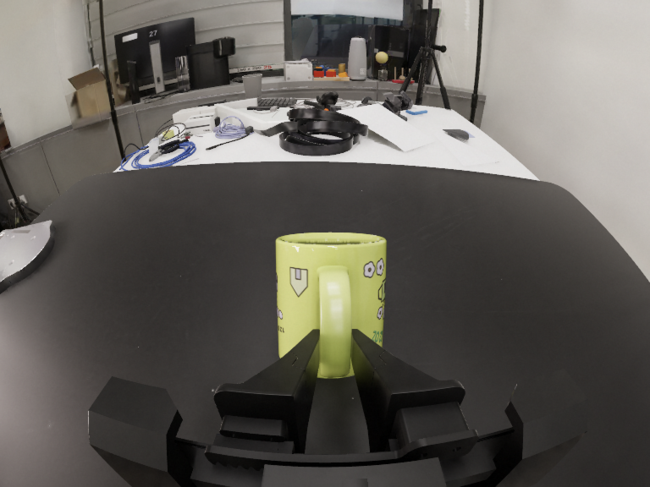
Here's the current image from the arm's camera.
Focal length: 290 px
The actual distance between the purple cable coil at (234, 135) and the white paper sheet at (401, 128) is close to twenty inches.
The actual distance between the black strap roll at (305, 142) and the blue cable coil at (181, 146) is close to fifteen inches.
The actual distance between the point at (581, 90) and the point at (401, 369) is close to sixty-four inches.
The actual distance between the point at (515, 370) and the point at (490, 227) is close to ten inches.
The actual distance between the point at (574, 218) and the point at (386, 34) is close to sixty-one inches.
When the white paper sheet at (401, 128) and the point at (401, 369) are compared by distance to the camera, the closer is the point at (401, 369).
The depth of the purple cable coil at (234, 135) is thirty-two inches.
